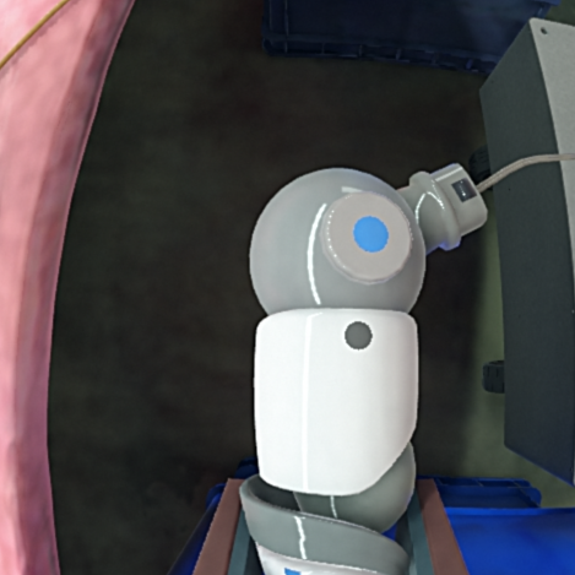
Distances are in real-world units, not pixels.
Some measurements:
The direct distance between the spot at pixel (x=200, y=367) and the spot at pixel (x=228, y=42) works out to 67.1 centimeters.
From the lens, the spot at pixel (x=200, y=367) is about 81.3 centimeters away.
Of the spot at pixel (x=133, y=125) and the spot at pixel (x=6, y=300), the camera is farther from the spot at pixel (x=133, y=125).
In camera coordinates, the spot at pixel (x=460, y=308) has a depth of 79.9 centimeters.
